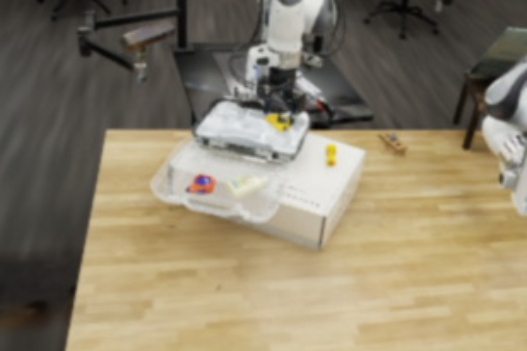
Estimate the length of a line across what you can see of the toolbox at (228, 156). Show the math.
Actual size ≈ 29.0 cm
Endpoints: (181, 142), (290, 176)
Size in pixels = √((290 − 181)² + (176 − 142)²) = 114 px
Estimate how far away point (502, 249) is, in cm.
151.4
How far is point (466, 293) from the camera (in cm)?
136.2
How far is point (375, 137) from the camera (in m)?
1.884
